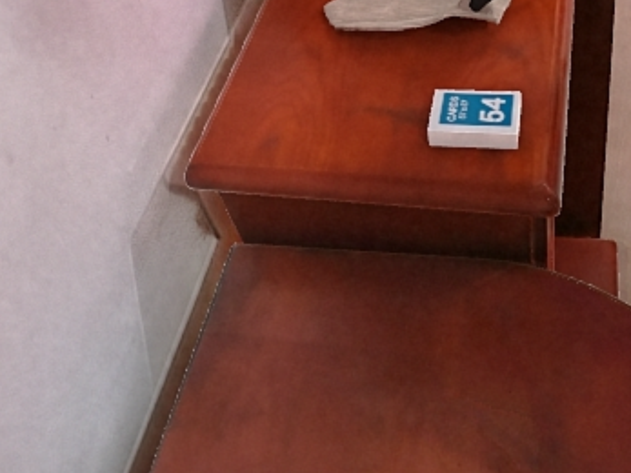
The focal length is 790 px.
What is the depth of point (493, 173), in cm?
66.8
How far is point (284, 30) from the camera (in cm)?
83.9
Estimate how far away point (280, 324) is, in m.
0.757
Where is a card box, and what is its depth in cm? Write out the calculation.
Position in the image: (493, 122)
Opposite edges: (429, 118), (519, 120)
Size in the image = sqrt((519 - 429)^2 + (120 - 118)^2) = 90 px
Physical size: about 7.9 cm
Depth = focal length * physical size / size in the image = 790 * 7.9 / 90 = 69.3 cm
